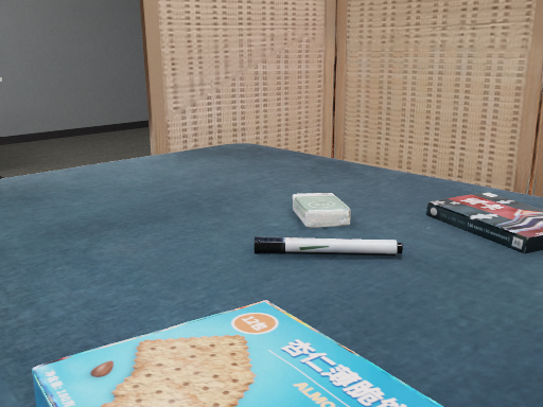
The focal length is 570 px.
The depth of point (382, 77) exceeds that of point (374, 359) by 91.6 cm.
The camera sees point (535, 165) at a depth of 107.2 cm.
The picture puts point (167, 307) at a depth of 45.1 cm.
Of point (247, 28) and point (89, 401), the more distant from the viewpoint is point (247, 28).
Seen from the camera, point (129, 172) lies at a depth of 93.2 cm.
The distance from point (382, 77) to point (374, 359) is 101.2 cm.
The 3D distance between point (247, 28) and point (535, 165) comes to 63.9 cm.
